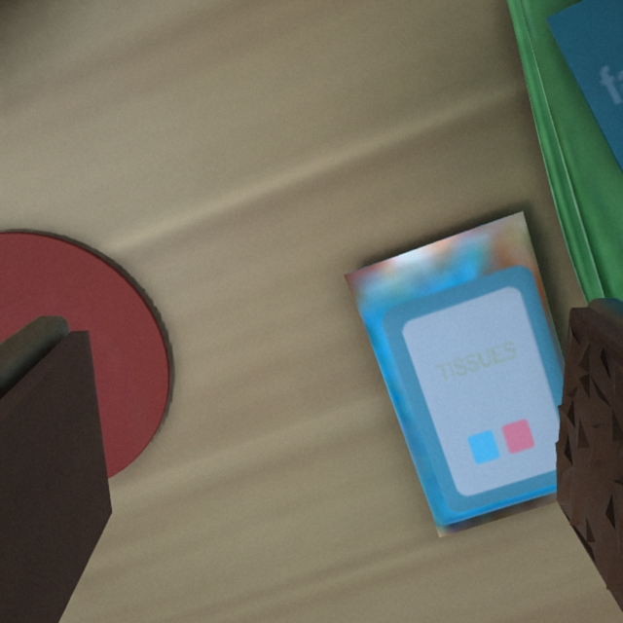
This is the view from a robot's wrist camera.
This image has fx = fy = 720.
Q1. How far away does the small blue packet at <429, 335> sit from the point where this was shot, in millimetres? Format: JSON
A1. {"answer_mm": 213}

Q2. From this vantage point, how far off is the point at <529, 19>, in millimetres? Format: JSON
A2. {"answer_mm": 186}

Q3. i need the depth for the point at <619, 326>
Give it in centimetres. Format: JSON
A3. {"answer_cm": 8}

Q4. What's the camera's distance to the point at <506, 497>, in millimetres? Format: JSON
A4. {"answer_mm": 229}

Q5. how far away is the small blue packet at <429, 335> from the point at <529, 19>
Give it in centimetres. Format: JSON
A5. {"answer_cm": 9}

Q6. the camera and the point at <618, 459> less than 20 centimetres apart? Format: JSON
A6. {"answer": true}

